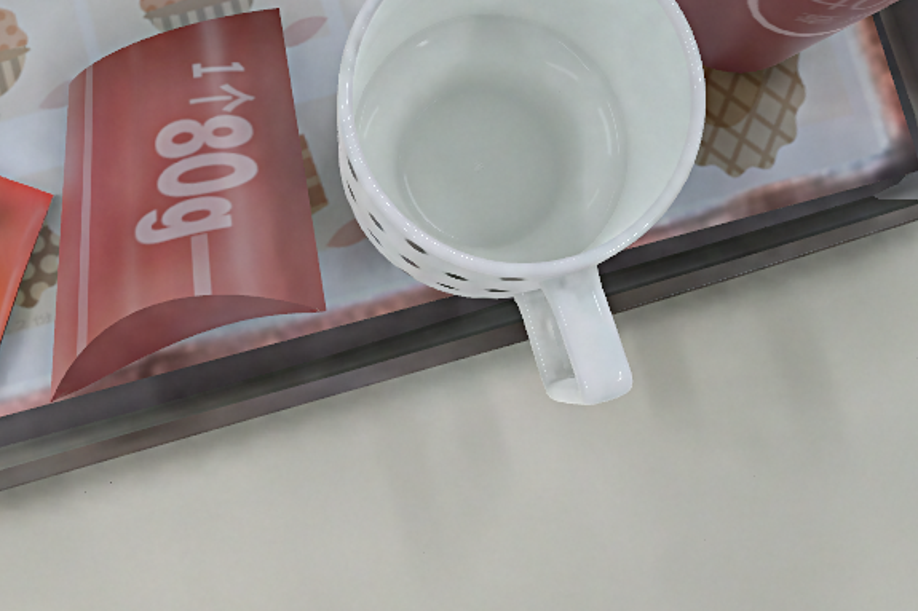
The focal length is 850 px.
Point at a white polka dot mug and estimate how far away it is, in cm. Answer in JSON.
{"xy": [454, 168], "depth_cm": 28.3}
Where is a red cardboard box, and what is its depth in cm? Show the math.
Pixel: (136, 225)
Edge pixels: (139, 41), (185, 337)
Apparent size = sqrt((185 - 139)**2 + (337 - 41)**2) = 300 px
Real size ~ 9.2 cm
Depth = focal length * real size / apparent size = 850 * 9.2 / 300 = 26.1 cm
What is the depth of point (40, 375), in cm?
28.5
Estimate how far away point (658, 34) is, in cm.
22.0
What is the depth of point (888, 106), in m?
0.292
